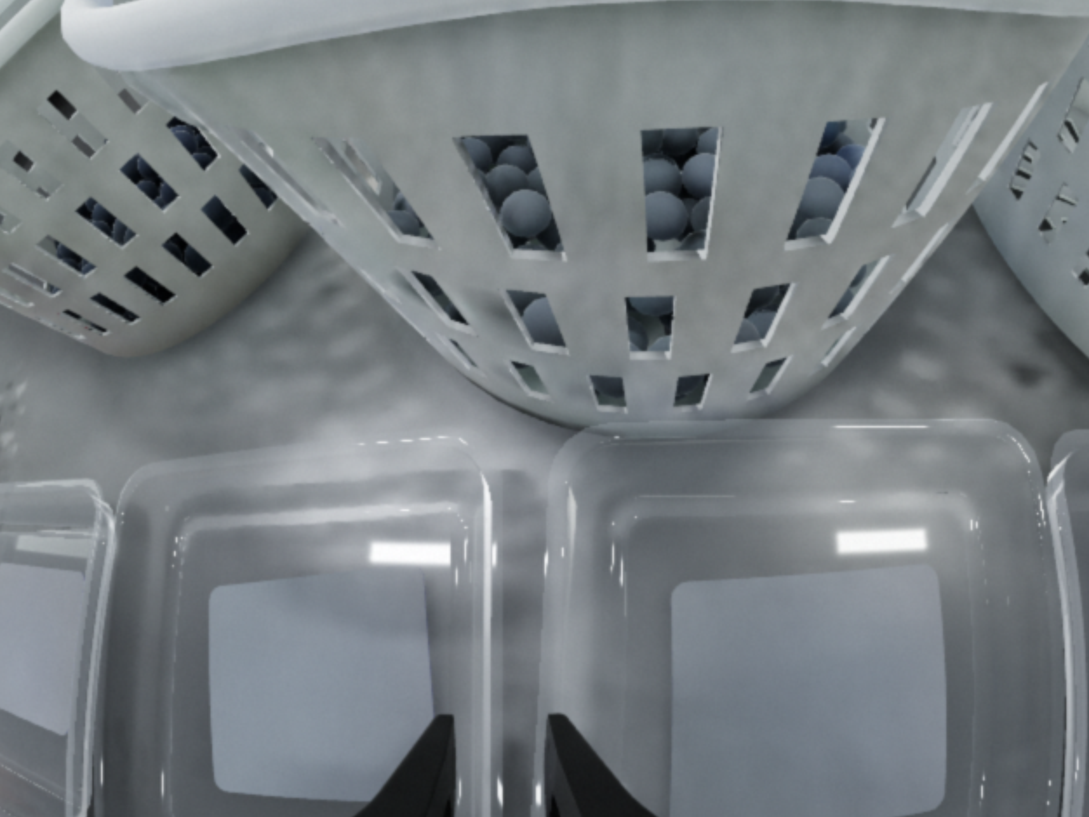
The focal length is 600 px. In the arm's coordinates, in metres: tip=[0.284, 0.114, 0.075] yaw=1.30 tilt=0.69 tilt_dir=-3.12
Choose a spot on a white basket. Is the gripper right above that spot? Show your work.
White basket: pixel (14, 79)
Where the gripper would land: (527, 724)
Offset right in the picture ≈ -0.087 m
Offset up in the picture ≈ 0.121 m
Picture right, in the arm's axes = (cos(yaw), sin(yaw)) = (cos(1.30), sin(1.30)) = (0.267, 0.964)
Picture up, in the arm's axes = (-sin(yaw), cos(yaw)) = (-0.964, 0.267)
Move = offset right × picture right + offset up × picture up = -0.087 × (0.267, 0.964) + 0.121 × (-0.964, 0.267) = (-0.140, -0.052) m
New position = tip + move = (0.284, 0.114) + (-0.140, -0.052) = (0.144, 0.062) m
Length of the move = √((-0.140)² + (-0.052)²) = 0.149 m
Lined up (within 0.02 m)? 0.149 ≥ 0.02, so no
